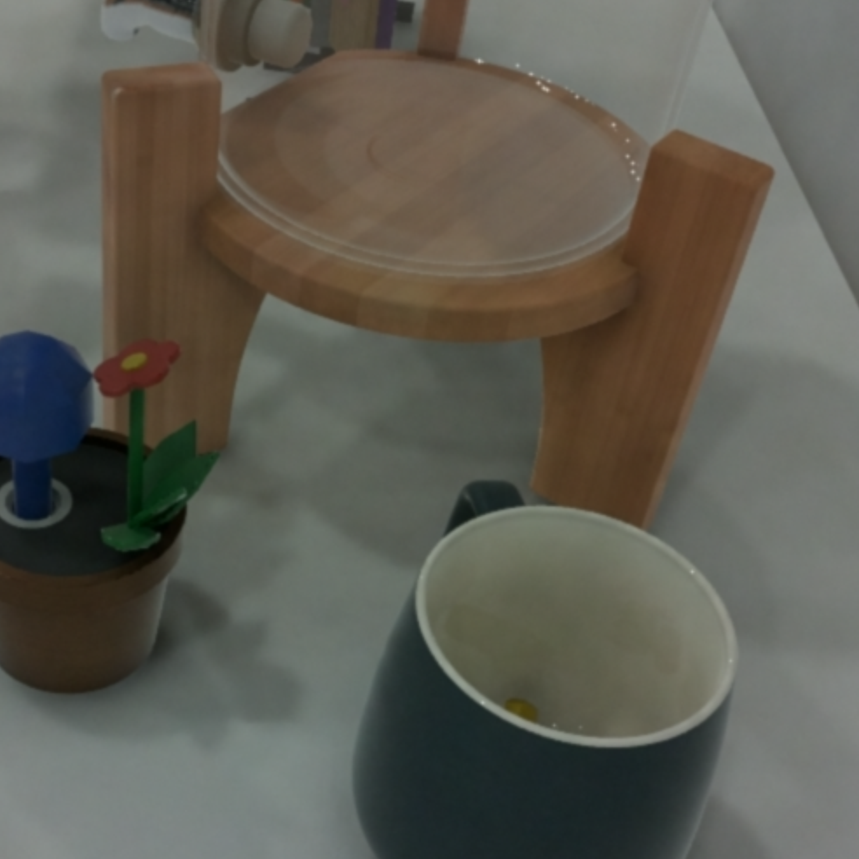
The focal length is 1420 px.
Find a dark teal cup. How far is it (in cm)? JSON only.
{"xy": [608, 711], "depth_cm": 40.8}
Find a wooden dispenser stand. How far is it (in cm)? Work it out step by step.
Pixel: (624, 388)
Edge pixels: (101, 235), (715, 340)
Apparent span = sqrt((715 - 101)**2 + (340 - 235)**2) = 623 px
Actual span ~ 18.8 cm
Distance from the camera = focal length * actual span / apparent span = 1420 * 18.8 / 623 = 42.9 cm
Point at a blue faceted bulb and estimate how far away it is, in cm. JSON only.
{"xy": [23, 395], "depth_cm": 36.3}
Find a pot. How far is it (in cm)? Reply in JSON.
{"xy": [72, 582], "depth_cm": 37.9}
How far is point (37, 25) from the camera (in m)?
0.741
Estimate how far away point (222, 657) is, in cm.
43.6
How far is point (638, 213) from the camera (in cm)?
41.7
